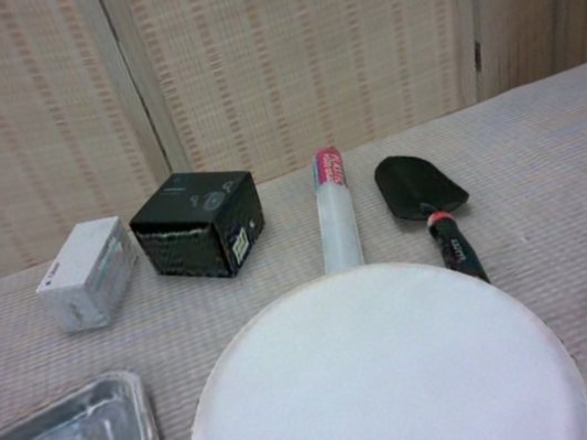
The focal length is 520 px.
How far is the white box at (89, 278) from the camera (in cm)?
59.0
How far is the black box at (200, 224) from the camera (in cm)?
61.1
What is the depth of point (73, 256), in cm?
58.1
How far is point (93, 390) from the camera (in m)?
0.480
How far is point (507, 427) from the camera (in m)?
0.242
